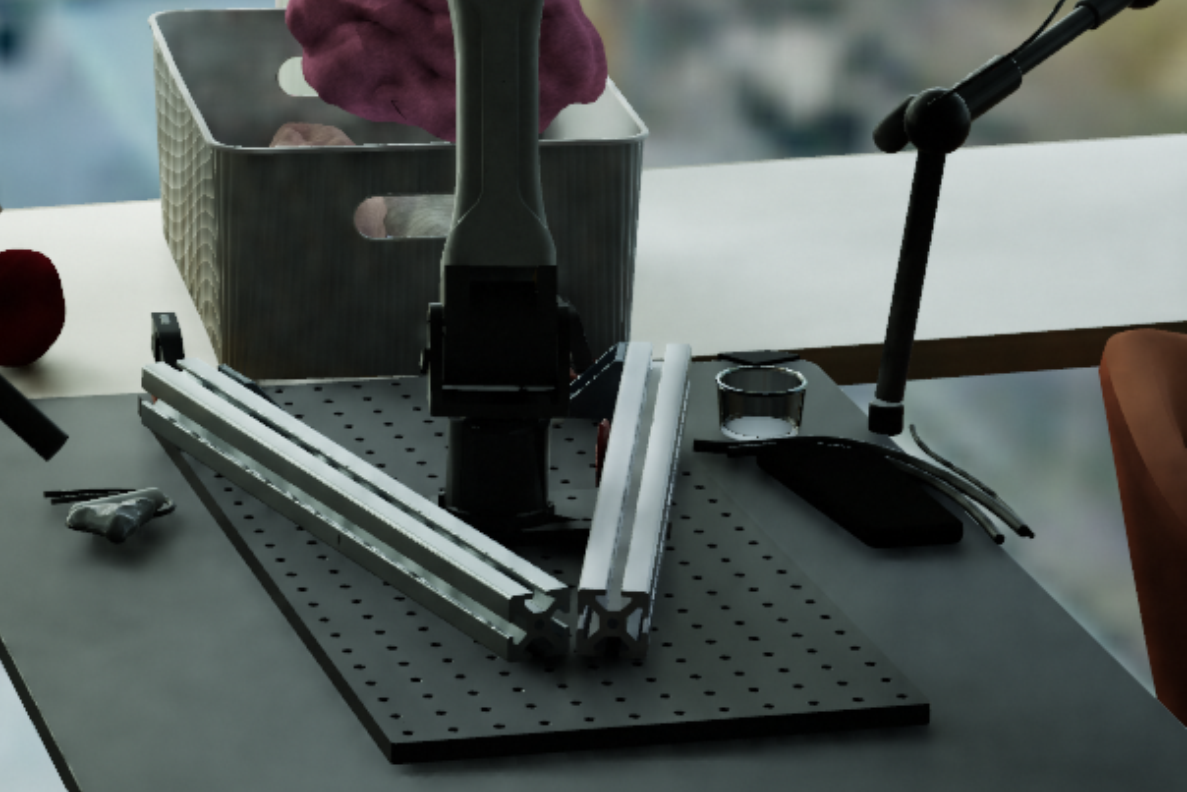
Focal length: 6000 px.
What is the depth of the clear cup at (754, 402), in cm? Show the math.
Actual size ≈ 5.3 cm
Endpoints: (717, 402), (803, 402)
Size in the image = 803 - 717 = 86 px
Depth = focal length × actual size / size in the image = 6000 × 5.3 / 86 = 369.8 cm
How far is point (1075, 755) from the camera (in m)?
3.233
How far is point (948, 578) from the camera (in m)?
3.502
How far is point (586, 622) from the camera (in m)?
3.364
